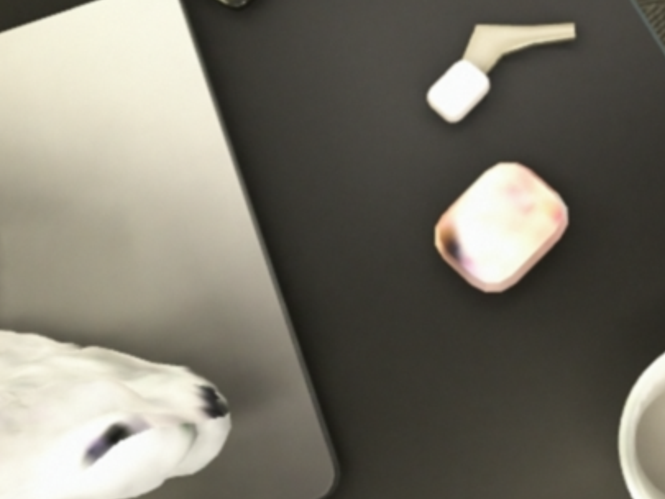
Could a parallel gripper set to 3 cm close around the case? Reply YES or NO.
NO
